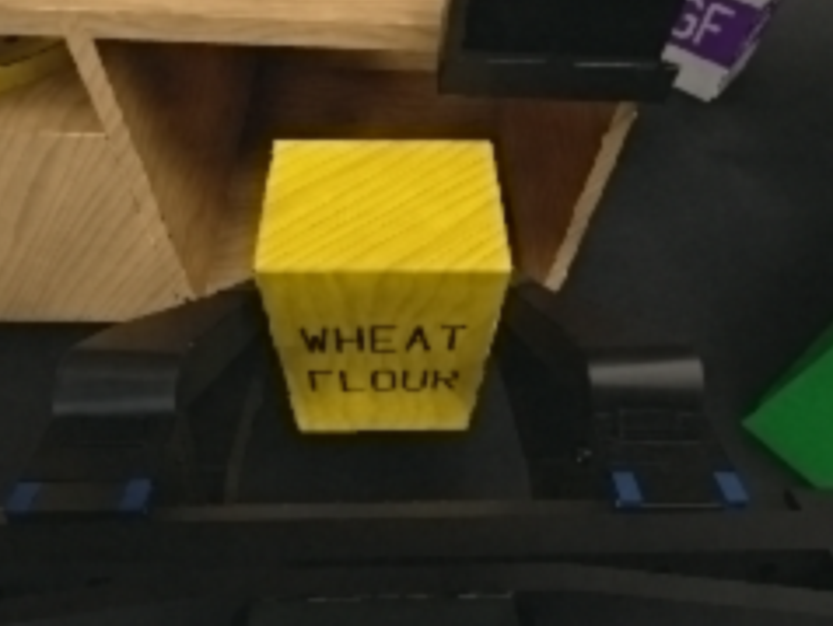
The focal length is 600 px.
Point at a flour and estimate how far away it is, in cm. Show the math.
Position in the image: (386, 267)
Edges: (259, 285), (506, 285)
Apparent span = 506 - 259 = 247 px
Real span ≈ 4.9 cm
Distance from the camera = focal length * real span / apparent span = 600 * 4.9 / 247 = 11.9 cm
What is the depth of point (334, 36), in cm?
13.8
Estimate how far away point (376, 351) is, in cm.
13.9
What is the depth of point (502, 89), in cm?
13.7
